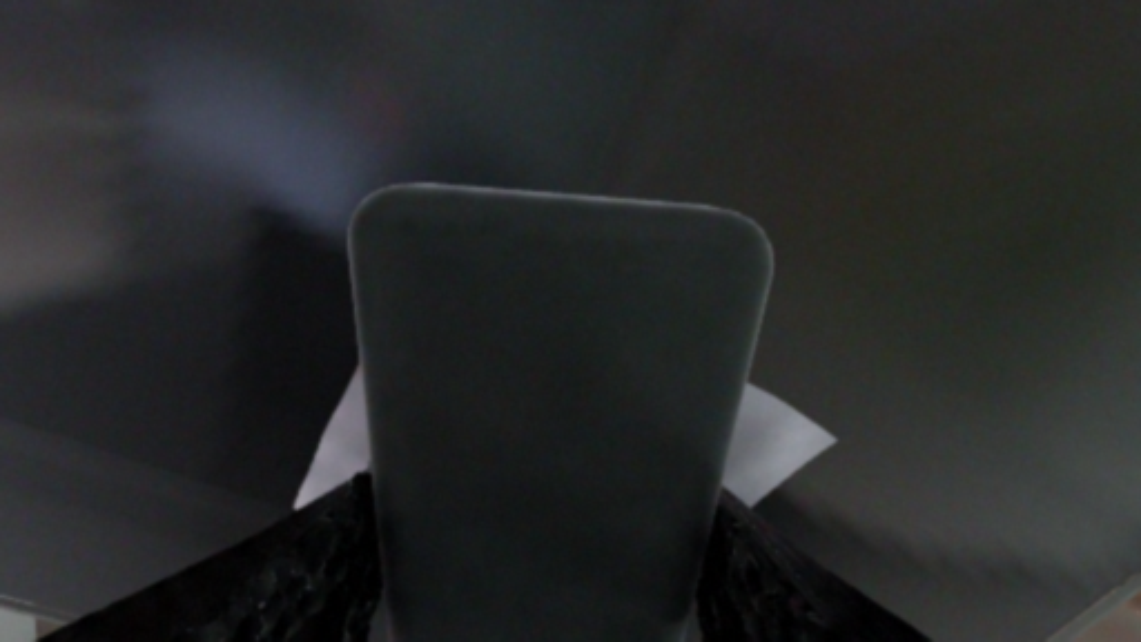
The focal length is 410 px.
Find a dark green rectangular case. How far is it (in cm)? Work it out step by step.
Pixel: (511, 451)
Opposite edges: (365, 412), (739, 412)
Apparent span = 739 - 365 = 374 px
Physical span ~ 6.1 cm
Distance from the camera = focal length * physical span / apparent span = 410 * 6.1 / 374 = 6.7 cm
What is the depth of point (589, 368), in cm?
6.3
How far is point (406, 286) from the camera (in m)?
0.060
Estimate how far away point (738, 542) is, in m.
0.069
